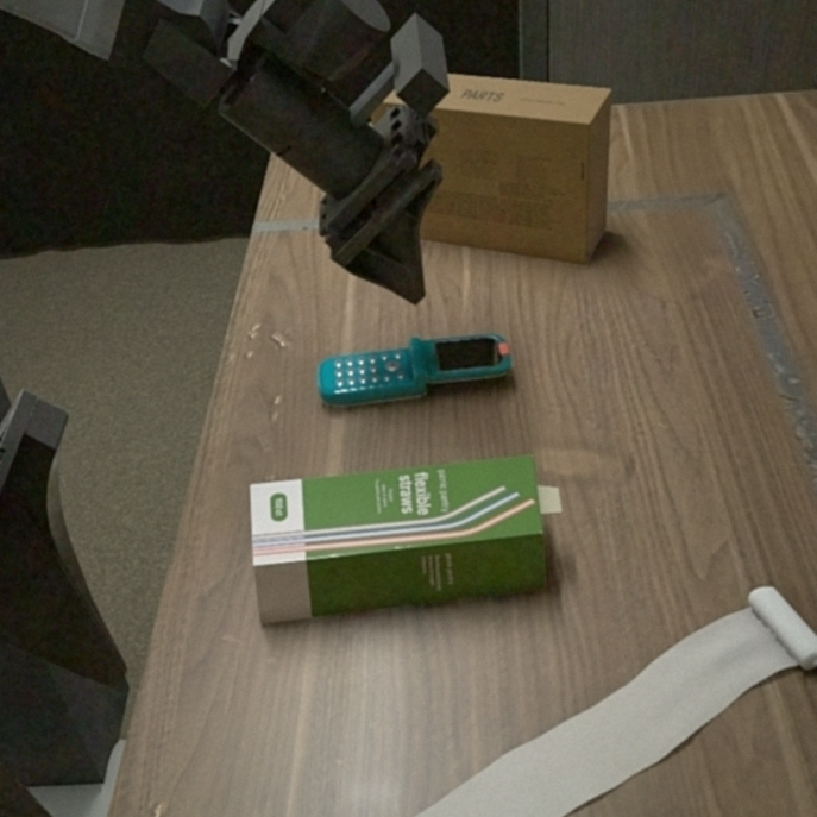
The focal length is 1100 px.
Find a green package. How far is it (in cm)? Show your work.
Position in the image: (324, 554)
Edge pixels: (253, 554), (542, 523)
Size in pixels = sqrt((542 - 253)^2 + (554 - 523)^2) = 291 px
True size ≈ 18.3 cm
Distance from the camera = focal length * true size / size in pixels = 1100 * 18.3 / 291 = 69.2 cm
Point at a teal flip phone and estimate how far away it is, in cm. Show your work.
Position in the image: (340, 379)
Edge pixels: (318, 391), (507, 344)
Size in pixels = sqrt((507 - 318)^2 + (391 - 344)^2) = 195 px
True size ≈ 15.6 cm
Distance from the camera = focal length * true size / size in pixels = 1100 * 15.6 / 195 = 88.0 cm
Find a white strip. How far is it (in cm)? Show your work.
Position in the image: (754, 649)
Edge pixels: (551, 729), (595, 796)
Size in pixels = sqrt((595 - 551)^2 + (796 - 729)^2) = 80 px
True size ≈ 4.7 cm
Distance from the camera = focal length * true size / size in pixels = 1100 * 4.7 / 80 = 64.6 cm
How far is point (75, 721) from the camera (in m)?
1.148
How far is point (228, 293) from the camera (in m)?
2.574
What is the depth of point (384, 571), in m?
0.701
